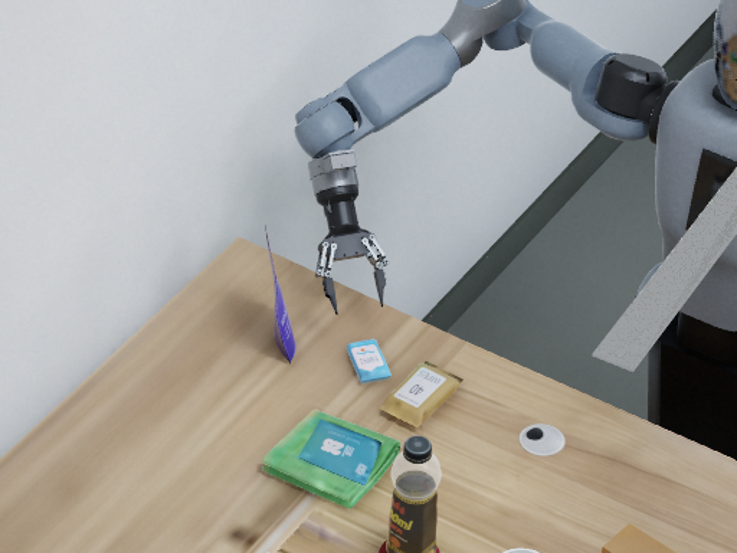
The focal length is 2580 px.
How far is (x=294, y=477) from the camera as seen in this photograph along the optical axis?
3916 mm

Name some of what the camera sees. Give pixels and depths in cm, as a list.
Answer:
- purple package [282, 321]: 410.3 cm
- green folded cloth [308, 475]: 390.8 cm
- small light blue packet [363, 353]: 413.3 cm
- plastic bottle [405, 526]: 374.1 cm
- flat blue rectangle [362, 451]: 394.4 cm

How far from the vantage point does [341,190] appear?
4124mm

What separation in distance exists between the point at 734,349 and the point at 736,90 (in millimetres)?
516

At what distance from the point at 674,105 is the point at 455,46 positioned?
1.538ft

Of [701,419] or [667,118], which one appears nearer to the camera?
[667,118]

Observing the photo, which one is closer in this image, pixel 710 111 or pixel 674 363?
pixel 710 111

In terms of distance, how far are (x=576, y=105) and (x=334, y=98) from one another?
405mm

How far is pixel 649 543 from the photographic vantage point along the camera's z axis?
3.754 m

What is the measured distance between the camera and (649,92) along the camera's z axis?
3.944 meters

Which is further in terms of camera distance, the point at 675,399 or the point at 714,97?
the point at 675,399

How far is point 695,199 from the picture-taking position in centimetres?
388.0

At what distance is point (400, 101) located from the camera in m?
4.164

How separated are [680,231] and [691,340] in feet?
0.838

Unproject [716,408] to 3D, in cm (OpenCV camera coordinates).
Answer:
(56.5, 21.4, 419.7)

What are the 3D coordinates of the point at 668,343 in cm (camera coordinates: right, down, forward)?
(48.2, 10.7, 414.9)

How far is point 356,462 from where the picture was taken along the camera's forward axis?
3.926 metres

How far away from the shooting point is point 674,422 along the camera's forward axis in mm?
4295
